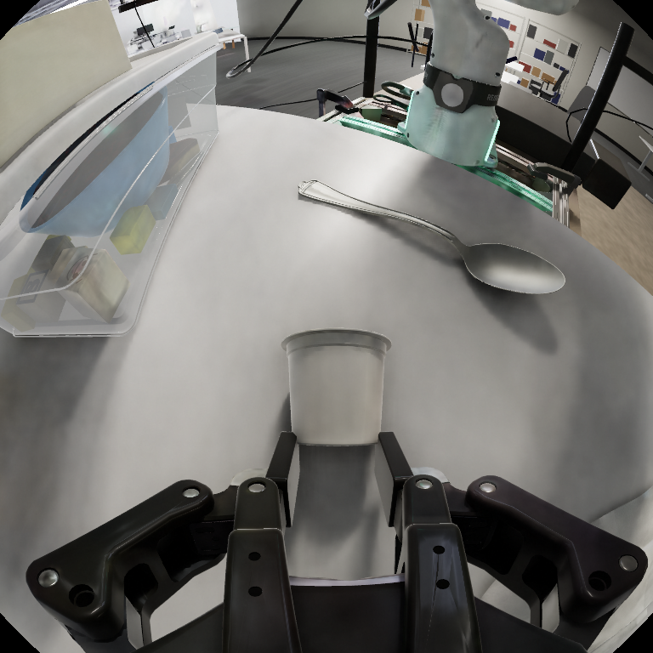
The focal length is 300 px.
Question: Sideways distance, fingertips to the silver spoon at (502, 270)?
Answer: Right: 0.123 m

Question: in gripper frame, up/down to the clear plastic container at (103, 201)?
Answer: Up: 0.118 m

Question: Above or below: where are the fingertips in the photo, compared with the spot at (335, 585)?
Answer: Above

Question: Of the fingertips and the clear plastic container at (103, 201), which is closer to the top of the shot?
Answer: The clear plastic container at (103, 201)

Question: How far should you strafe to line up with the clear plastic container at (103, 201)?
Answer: Left: 0.120 m

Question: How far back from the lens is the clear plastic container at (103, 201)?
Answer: 0.116 m

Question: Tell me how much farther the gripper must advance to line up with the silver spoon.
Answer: 0.077 m

